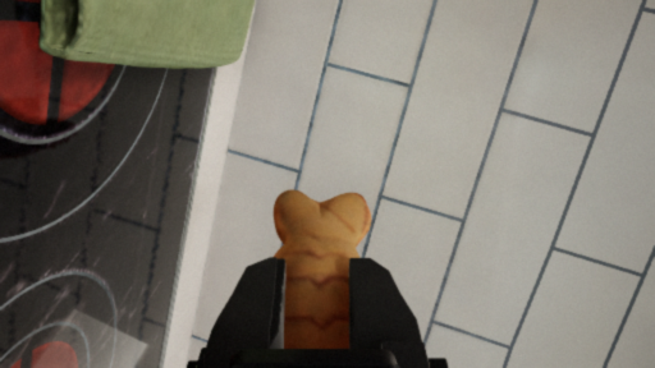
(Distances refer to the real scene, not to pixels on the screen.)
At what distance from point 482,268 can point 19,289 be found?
0.18 metres

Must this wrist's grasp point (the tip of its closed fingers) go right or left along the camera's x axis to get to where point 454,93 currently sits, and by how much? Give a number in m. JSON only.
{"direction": "right", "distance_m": 0.055}

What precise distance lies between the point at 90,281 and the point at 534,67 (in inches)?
7.05

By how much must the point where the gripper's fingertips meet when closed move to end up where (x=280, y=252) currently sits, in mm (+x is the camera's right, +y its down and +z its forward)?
(-11, -11, 4)

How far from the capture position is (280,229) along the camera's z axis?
0.591ft

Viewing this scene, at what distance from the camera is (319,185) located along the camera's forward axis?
0.26m

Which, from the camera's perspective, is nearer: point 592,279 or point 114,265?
point 114,265

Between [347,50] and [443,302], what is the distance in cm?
11.9

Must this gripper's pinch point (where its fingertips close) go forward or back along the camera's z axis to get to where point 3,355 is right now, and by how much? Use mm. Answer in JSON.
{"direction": "back", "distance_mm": 20}

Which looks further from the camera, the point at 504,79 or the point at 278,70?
the point at 278,70

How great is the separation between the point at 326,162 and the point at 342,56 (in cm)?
4.7

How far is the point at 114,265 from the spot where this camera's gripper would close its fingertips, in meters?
0.07

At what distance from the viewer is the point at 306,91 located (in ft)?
0.83

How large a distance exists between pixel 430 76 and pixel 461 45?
0.02 metres

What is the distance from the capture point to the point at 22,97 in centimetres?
12.4

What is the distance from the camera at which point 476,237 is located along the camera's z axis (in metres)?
0.25

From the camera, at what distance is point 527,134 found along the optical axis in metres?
0.23

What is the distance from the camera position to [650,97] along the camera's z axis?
0.726 feet

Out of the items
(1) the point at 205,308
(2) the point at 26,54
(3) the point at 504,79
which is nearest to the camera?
(2) the point at 26,54

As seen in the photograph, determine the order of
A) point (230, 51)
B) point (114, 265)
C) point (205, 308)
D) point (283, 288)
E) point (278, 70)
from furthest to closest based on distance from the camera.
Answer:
point (205, 308)
point (278, 70)
point (230, 51)
point (114, 265)
point (283, 288)

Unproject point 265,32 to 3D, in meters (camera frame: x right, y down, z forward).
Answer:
(-0.027, -0.066, 0.250)

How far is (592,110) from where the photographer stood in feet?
0.74

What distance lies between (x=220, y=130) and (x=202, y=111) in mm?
35

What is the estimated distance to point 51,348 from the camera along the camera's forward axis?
16.3cm

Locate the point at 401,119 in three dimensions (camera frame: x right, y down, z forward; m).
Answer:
(0.031, -0.027, 0.245)

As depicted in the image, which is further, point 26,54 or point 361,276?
point 361,276

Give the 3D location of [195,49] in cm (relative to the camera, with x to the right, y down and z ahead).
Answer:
(-4.2, -4.2, 18.1)
